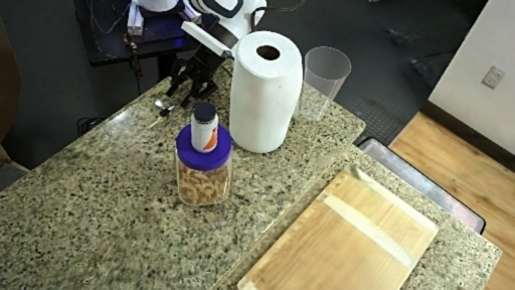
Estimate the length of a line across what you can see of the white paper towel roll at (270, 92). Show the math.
Real size ≈ 14.9 cm
Edges: (231, 88), (298, 96)
Size in pixels = sqrt((298 - 231)^2 + (96 - 88)^2) = 67 px
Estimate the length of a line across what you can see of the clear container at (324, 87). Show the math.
Real size ≈ 18.7 cm
Edges: (322, 117), (329, 47)
Size in pixels = sqrt((329 - 322)^2 + (117 - 47)^2) = 70 px
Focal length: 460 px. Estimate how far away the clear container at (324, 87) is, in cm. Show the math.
Distance from the camera = focal length * real size / size in pixels = 460 * 18.7 / 70 = 122.9 cm
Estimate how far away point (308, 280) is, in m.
1.063
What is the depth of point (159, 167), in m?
1.092
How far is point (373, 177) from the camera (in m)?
1.281
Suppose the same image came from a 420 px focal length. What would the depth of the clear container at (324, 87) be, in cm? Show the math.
Distance from the camera = focal length * real size / size in pixels = 420 * 18.7 / 70 = 112.2 cm
